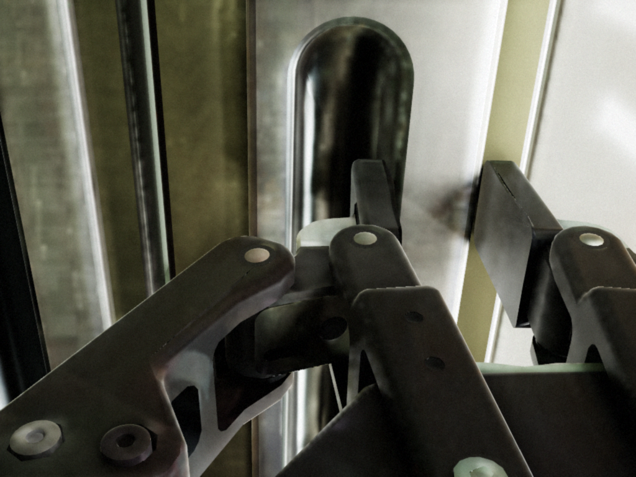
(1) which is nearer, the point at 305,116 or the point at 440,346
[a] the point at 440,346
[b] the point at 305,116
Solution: a
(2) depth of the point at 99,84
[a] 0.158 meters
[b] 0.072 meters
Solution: a
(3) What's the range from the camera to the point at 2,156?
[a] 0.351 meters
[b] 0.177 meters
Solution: b
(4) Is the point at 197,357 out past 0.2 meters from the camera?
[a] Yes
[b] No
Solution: b
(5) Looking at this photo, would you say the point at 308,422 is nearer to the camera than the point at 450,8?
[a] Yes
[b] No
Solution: b
